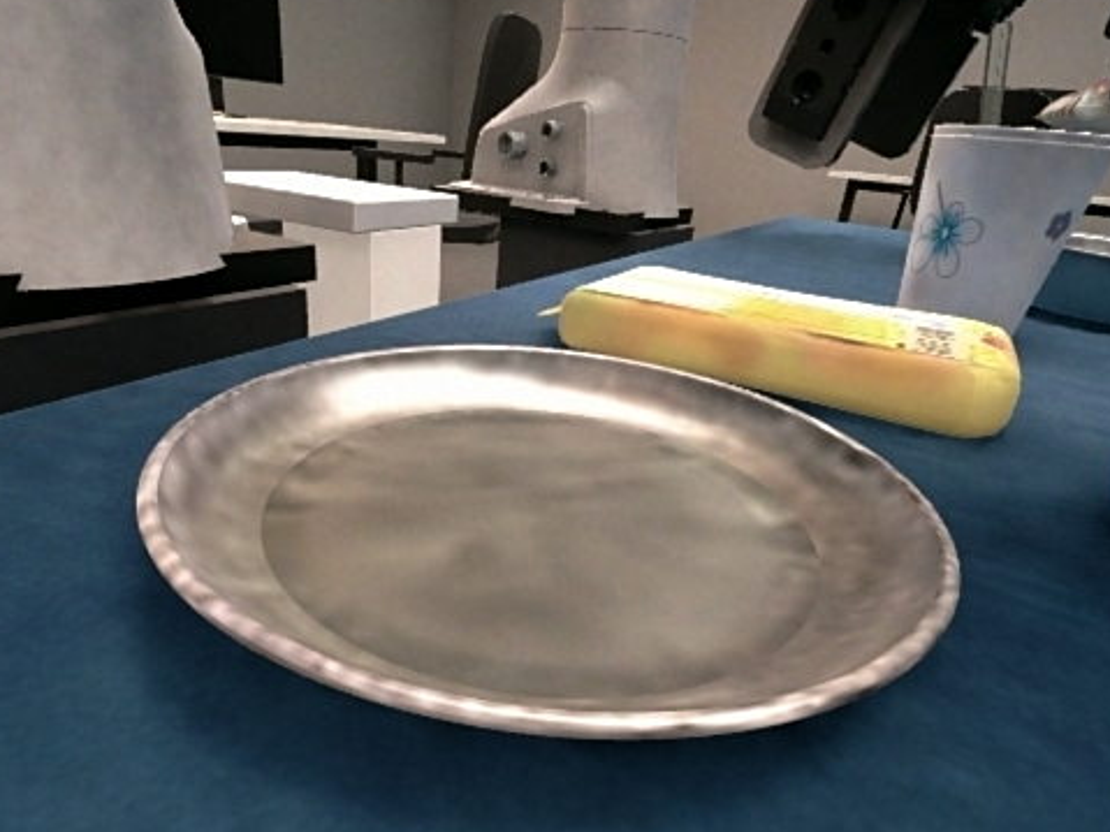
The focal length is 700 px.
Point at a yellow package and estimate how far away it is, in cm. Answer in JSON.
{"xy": [791, 337], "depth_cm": 21.3}
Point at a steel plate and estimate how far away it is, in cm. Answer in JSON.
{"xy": [724, 578], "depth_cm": 12.2}
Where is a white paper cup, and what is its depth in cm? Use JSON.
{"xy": [999, 221], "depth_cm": 30.0}
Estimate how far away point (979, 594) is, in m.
0.127
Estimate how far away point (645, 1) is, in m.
0.555
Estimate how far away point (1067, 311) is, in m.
0.393
